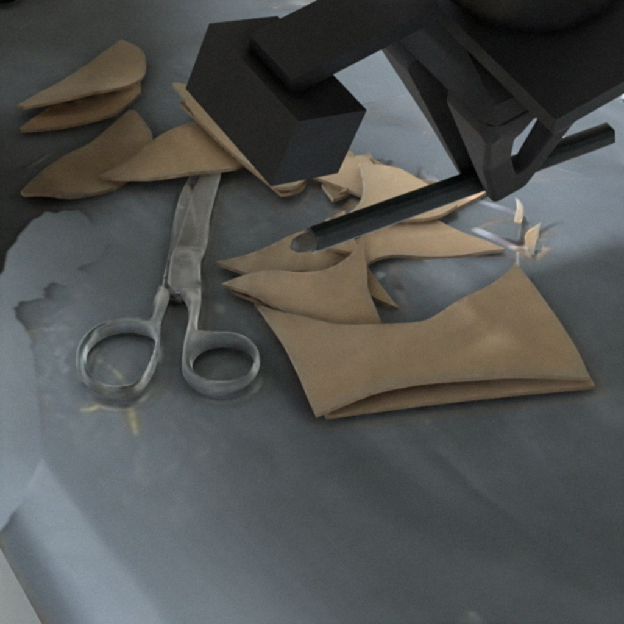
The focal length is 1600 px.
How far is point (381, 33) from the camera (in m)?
0.422
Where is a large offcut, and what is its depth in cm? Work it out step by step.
Location: (530, 331)
Opposite edges: (289, 356), (559, 320)
Span in the image = sqrt((559 - 289)**2 + (356 - 320)**2) = 272 px
True span ~ 10.3 cm
Depth = focal length * true span / span in the image = 1600 * 10.3 / 272 = 60.6 cm
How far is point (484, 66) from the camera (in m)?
0.443
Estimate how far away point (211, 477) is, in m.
0.525
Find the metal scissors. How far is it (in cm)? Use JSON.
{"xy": [183, 257], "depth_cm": 63.9}
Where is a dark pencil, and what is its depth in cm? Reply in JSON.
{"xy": [403, 212], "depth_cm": 51.3}
